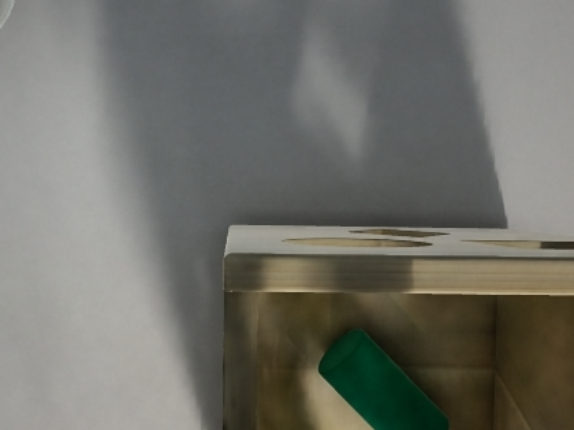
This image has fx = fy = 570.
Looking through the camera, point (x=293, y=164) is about 0.282 m away.
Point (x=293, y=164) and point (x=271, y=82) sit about 0.041 m from each other.
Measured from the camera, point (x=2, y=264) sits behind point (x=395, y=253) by 0.119 m.
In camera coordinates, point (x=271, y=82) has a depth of 0.280 m.
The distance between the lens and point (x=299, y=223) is 0.283 m.
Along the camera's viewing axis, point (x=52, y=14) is 0.267 m out.
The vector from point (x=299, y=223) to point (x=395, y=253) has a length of 0.137 m.
